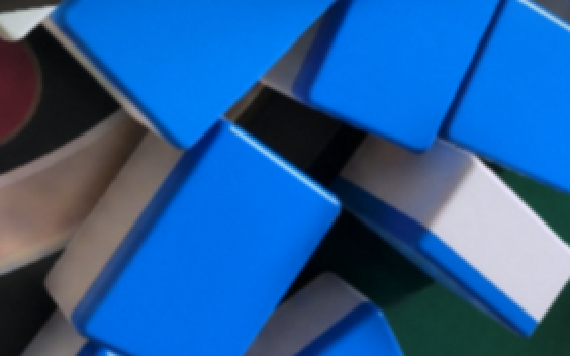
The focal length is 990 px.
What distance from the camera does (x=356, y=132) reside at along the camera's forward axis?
0.717 feet

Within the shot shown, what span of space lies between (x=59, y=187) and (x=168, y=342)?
0.036m

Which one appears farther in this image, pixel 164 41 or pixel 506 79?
pixel 506 79

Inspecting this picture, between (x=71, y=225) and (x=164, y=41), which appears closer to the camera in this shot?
(x=164, y=41)

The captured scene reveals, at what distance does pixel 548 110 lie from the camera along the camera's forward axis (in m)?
0.214

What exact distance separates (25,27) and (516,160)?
0.360 ft

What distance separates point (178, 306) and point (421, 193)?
5.2 cm

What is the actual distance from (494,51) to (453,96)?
0.013 meters

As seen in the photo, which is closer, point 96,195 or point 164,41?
point 164,41

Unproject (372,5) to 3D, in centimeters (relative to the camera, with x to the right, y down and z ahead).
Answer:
(1.6, -3.2, 18.3)

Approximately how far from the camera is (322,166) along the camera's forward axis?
0.712ft

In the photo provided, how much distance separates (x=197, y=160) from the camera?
17.7 centimetres

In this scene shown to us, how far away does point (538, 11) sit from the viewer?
20.4 centimetres

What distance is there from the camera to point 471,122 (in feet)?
0.670

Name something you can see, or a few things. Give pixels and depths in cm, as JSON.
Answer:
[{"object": "loose tile", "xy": [544, 126], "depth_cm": 21.5}]

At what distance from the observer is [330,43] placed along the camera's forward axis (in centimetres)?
18.2

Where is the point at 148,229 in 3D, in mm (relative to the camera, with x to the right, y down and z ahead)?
(-24, 9, 176)

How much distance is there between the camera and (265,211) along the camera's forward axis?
0.612 feet
